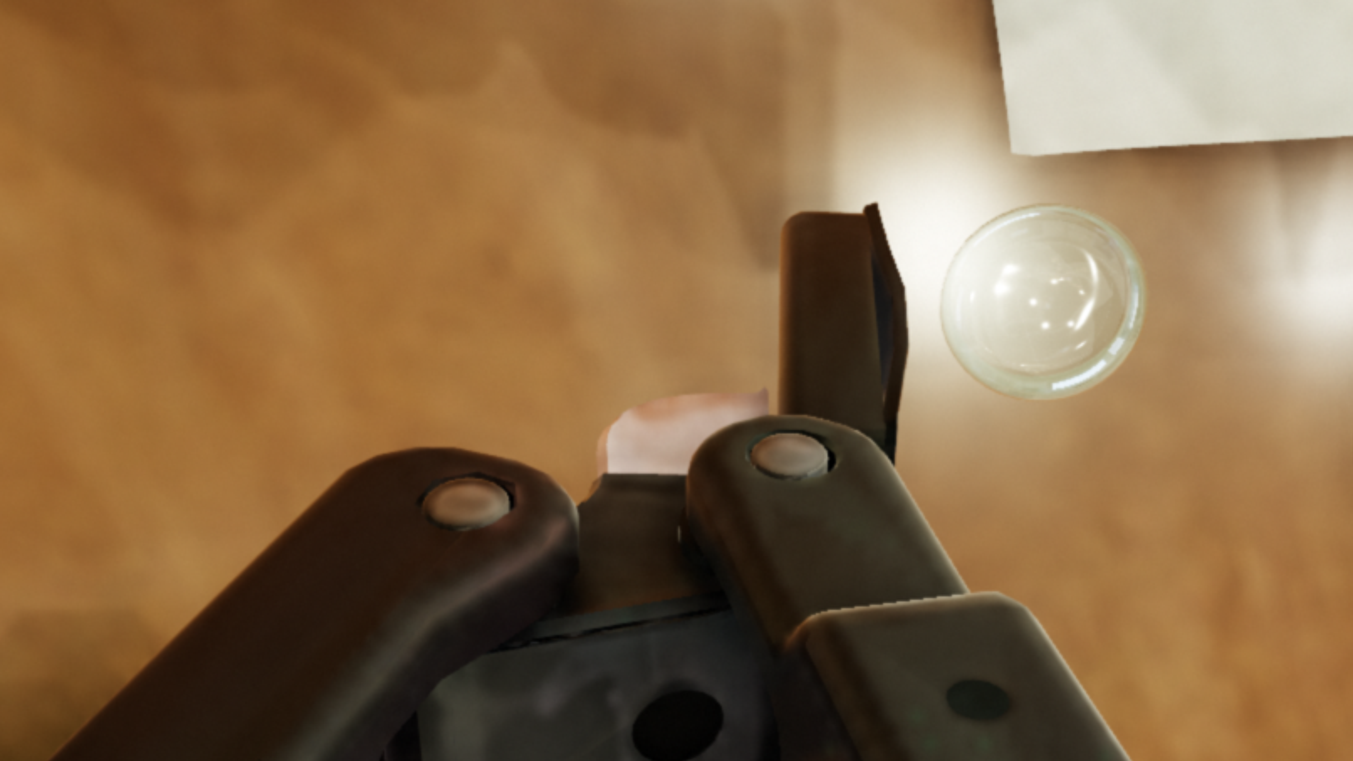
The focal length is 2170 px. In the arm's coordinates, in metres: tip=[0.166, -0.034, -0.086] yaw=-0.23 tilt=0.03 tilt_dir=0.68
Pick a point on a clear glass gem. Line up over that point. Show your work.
Clear glass gem: pixel (1031, 271)
Going straight down, the gripper lands at: (1097, 279)
Offset right in the picture ~ -0.005 m
Offset up in the picture ~ 0.001 m
Picture right, in the arm's axes = (cos(yaw), sin(yaw)) = (cos(-0.23), sin(-0.23)) = (0.974, -0.228)
Picture up, in the arm's axes = (-sin(yaw), cos(yaw)) = (0.228, 0.974)
Move = offset right * picture right + offset up * picture up = -0.005 * (0.974, -0.228) + 0.001 * (0.228, 0.974) = (-0.005, 0.002) m
Goal = tip + move = (0.166, -0.034) + (-0.005, 0.002) = (0.161, -0.032) m
Length of the move = sqrt((-0.005)**2 + 0.002**2) = 0.005 m
Lined up to begin with (within 0.02 m)? 0.005 < 0.02, so yes
